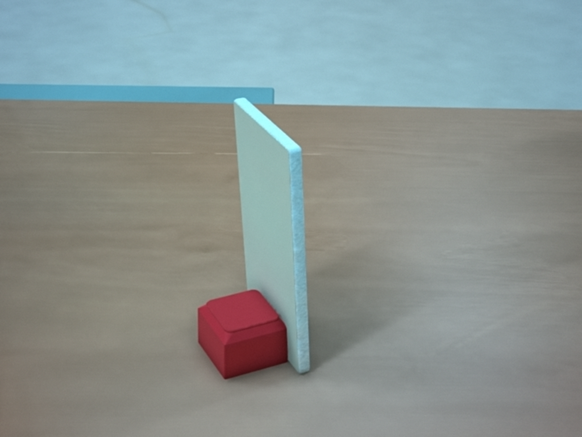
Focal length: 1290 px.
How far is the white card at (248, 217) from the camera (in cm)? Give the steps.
Physical span ≈ 12.3 cm
Opposite edges: (244, 97), (254, 371)
Apparent span = sqrt((254 - 244)^2 + (371 - 97)^2) = 274 px
Depth = focal length * physical span / apparent span = 1290 * 12.3 / 274 = 57.9 cm
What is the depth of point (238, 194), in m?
0.72
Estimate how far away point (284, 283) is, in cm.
56.7
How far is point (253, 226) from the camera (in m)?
0.58
